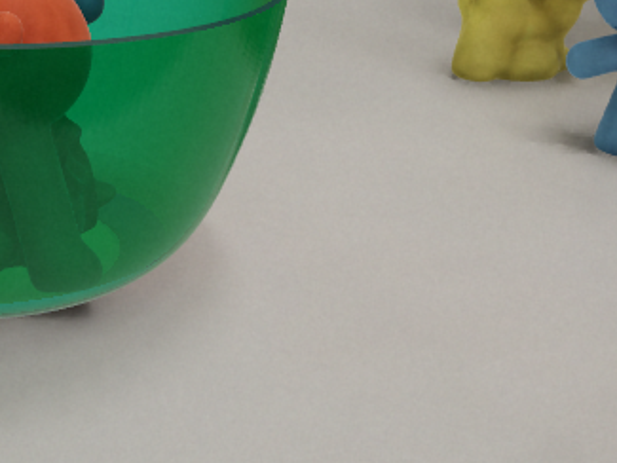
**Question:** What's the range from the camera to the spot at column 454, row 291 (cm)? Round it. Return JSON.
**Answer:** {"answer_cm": 33}

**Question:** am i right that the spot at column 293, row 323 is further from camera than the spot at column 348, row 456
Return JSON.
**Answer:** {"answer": true}

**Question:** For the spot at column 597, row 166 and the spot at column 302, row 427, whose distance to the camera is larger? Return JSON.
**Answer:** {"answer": "spot at column 597, row 166"}

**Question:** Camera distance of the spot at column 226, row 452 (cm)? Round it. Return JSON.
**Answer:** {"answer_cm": 25}

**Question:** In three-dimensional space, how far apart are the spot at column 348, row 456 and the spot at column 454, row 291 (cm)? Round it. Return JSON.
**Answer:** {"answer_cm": 8}

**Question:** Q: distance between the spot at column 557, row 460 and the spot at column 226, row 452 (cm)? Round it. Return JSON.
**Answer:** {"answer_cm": 7}

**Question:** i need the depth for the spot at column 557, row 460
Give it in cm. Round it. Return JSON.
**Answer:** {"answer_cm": 25}

